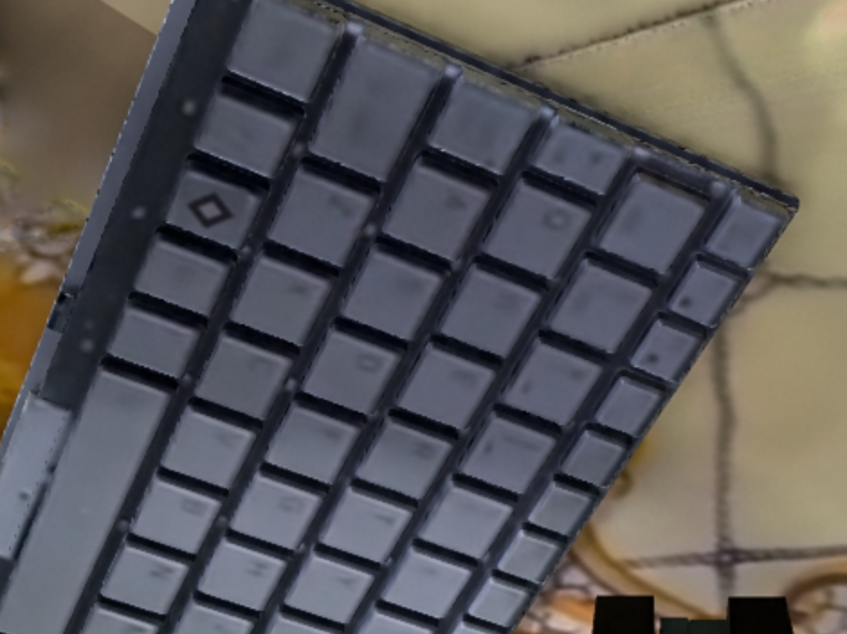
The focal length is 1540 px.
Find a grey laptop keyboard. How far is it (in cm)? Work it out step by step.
Pixel: (438, 382)
Opposite edges: (26, 399), (517, 623)
Size in the image = sqrt((517 - 26)^2 + (623 - 399)^2) = 540 px
Real size ≈ 10.6 cm
Distance from the camera = focal length * real size / size in the image = 1540 * 10.6 / 540 = 30.2 cm
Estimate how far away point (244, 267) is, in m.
0.271
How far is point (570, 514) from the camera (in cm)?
30.1
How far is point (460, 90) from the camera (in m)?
0.250
